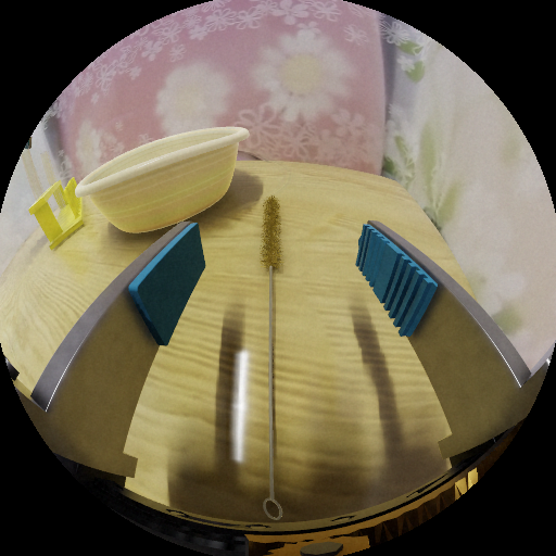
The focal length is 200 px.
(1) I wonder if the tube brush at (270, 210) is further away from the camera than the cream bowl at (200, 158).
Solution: Yes
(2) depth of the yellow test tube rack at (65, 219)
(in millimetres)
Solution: 217 mm
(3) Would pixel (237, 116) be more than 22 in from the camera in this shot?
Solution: No
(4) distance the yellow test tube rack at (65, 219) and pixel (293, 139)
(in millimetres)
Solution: 492 mm
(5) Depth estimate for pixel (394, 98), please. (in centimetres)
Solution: 20.8 cm
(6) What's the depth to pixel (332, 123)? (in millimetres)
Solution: 271 mm
